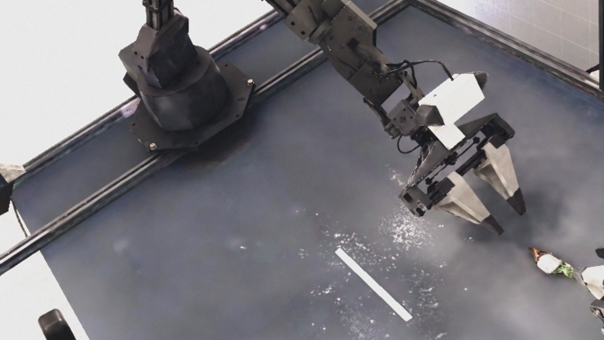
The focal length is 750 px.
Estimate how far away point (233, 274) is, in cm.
100.9
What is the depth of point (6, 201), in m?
1.27
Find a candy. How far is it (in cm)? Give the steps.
Pixel: (546, 264)
Opposite edges: (528, 249), (572, 278)
Span in pixels = sqrt((572 - 528)^2 + (278 - 249)^2) = 53 px
Real span: about 6.2 cm
Depth = focal length * real span / span in pixels = 750 * 6.2 / 53 = 87.7 cm
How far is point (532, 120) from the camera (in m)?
1.05
